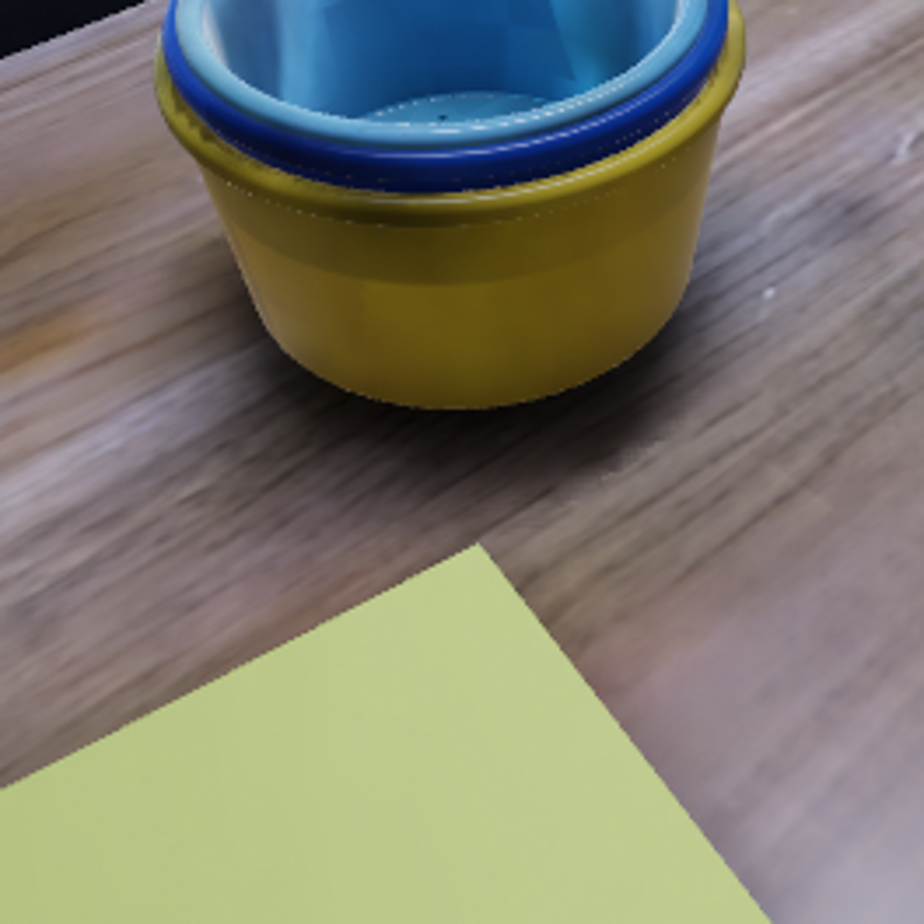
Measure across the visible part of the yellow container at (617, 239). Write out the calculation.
True size ≈ 7.0 cm
Edges: (224, 231), (706, 186)
Size in pixels = √((706 - 224)² + (231 - 186)²) = 484 px
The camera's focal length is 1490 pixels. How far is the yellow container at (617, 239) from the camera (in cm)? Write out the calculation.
Distance from the camera = focal length · true size / size in pixels = 1490 · 7.0 / 484 = 21.5 cm
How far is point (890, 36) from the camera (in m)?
0.312
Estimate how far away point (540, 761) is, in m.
0.180
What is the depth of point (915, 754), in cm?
18.6
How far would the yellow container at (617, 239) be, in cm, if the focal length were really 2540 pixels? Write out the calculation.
Distance from the camera = focal length · true size / size in pixels = 2540 · 7.0 / 484 = 36.7 cm
